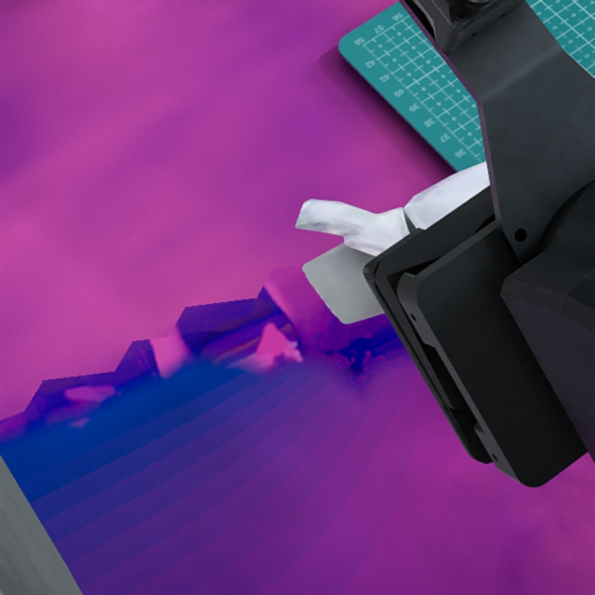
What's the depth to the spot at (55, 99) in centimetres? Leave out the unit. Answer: 61.5
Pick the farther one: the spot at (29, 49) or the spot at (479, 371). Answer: spot at (29, 49)
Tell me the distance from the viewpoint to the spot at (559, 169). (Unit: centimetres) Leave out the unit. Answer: 35.4
